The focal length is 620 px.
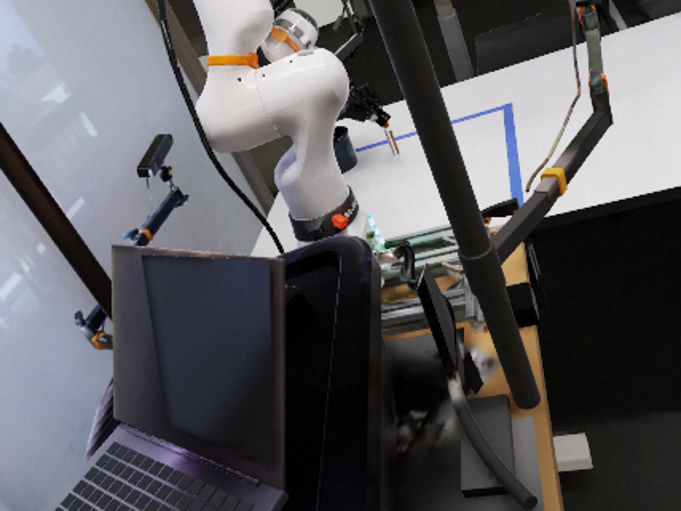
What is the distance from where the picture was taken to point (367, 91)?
151.0cm

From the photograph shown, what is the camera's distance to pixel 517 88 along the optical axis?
5.269ft

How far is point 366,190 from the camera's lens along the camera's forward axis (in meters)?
1.489

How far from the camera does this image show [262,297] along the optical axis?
58.1 centimetres

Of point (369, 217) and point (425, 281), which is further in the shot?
point (369, 217)

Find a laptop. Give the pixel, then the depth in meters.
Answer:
(187, 328), 0.666 meters

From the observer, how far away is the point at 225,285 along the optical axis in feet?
2.026

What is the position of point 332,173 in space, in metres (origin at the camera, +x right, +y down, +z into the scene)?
(-0.013, -0.135, 1.026)

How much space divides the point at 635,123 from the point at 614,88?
7.24 inches

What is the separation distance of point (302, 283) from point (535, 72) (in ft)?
3.547

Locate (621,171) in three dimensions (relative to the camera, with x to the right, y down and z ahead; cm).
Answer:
(52.1, -15.5, 115.6)

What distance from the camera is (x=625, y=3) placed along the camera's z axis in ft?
7.700

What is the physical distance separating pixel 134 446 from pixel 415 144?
1078 millimetres

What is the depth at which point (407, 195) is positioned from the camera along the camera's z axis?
1394 mm

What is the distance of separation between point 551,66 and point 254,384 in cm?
136.5

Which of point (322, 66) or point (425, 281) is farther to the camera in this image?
point (322, 66)

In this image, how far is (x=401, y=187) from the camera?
1.435 m

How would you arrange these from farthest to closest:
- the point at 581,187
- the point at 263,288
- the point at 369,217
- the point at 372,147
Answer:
the point at 372,147, the point at 581,187, the point at 369,217, the point at 263,288
